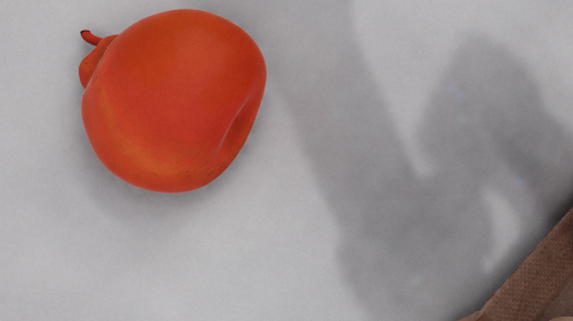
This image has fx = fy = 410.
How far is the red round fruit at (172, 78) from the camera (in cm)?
19.9
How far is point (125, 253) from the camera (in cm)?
21.3
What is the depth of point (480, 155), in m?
0.277
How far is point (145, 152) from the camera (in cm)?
18.2
